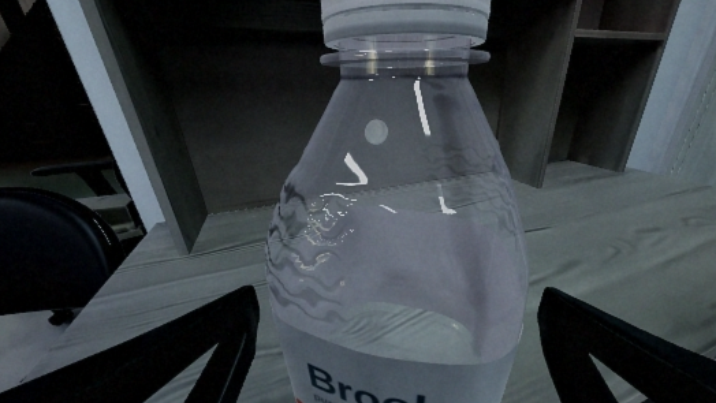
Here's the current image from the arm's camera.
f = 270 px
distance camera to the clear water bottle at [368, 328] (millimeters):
48
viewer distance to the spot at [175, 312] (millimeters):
289
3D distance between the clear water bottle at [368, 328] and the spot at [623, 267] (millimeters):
394
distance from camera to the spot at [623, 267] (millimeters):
284
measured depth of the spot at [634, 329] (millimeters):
56
